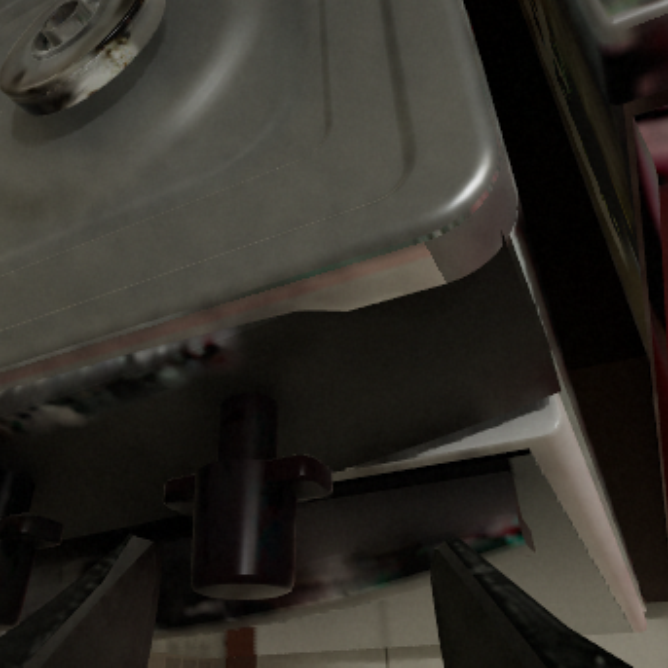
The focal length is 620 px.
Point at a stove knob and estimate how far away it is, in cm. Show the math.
Location: (248, 559)
Edge pixels: (203, 595), (278, 416)
Apparent size = sqrt((278 - 203)^2 + (595 - 416)^2) = 194 px
Physical size ≈ 4.5 cm
Depth = focal length * physical size / apparent size = 620 * 4.5 / 194 = 14.4 cm
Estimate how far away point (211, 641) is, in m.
0.606
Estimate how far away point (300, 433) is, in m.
0.180
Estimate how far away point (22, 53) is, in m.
0.229
